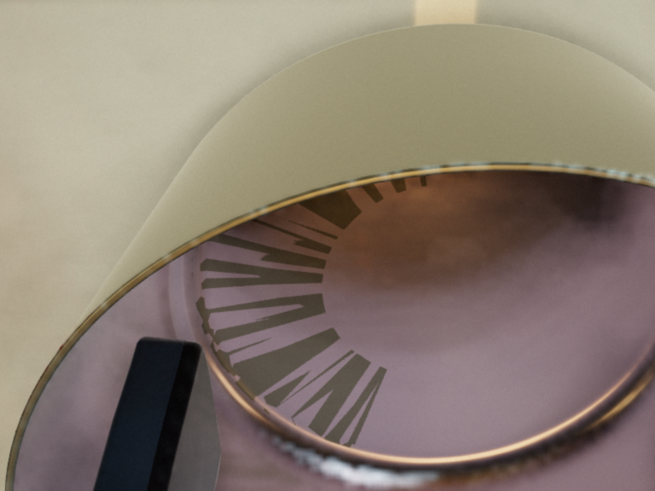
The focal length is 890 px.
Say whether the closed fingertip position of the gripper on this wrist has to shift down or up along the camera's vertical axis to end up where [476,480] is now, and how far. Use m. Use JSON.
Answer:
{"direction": "down", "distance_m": 0.022}

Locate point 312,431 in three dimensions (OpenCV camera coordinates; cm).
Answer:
(-0.2, 2.9, 13.7)

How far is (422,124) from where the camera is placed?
0.067 metres

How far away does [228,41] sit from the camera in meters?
0.110

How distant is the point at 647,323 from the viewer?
12.3 centimetres

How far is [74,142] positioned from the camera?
0.392 ft

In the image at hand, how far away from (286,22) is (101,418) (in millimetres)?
51

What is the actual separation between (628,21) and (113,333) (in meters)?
0.071

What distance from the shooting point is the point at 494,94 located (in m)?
0.073

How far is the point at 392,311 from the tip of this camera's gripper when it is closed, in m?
0.020

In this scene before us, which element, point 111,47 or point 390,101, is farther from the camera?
point 111,47

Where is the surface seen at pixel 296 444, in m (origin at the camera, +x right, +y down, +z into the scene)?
(-0.005, 0.031, 0.137)

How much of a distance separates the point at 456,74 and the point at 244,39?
0.040m

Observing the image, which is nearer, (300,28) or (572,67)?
(572,67)

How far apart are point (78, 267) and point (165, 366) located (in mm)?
46

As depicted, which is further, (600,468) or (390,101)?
(600,468)

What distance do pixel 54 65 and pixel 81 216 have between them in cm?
2.3

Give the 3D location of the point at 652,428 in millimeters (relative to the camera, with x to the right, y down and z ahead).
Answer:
(46, 26, 125)

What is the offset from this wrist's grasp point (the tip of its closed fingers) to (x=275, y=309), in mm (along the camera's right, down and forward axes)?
(-21, -6, 19)

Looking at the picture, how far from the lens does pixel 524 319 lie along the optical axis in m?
0.123

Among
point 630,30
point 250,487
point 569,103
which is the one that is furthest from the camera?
point 250,487

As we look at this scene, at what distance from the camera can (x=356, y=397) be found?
13.3 centimetres

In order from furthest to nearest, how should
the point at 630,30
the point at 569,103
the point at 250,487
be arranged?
the point at 250,487
the point at 630,30
the point at 569,103

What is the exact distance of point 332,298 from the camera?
0.122m

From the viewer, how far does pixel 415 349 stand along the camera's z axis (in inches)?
5.01

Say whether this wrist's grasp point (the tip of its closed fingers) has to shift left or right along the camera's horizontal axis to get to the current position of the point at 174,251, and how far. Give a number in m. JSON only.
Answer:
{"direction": "left", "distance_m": 0.025}
